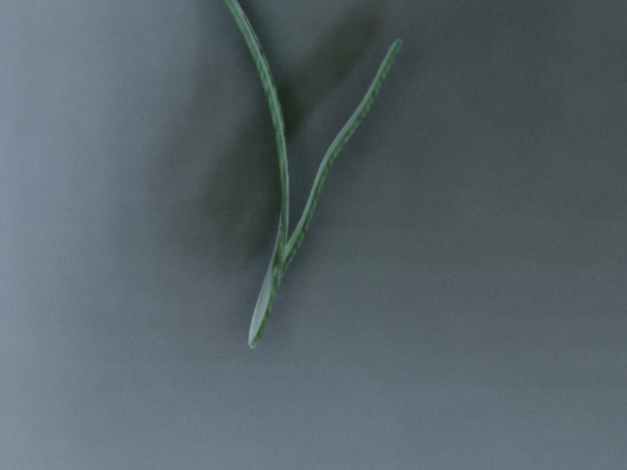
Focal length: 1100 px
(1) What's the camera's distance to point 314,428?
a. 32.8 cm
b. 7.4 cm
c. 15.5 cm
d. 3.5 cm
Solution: c.
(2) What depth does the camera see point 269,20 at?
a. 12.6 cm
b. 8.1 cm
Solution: a.
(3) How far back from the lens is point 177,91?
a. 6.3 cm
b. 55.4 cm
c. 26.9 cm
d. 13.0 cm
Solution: d.
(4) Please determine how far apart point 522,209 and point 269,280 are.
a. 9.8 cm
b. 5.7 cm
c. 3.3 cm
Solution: c.
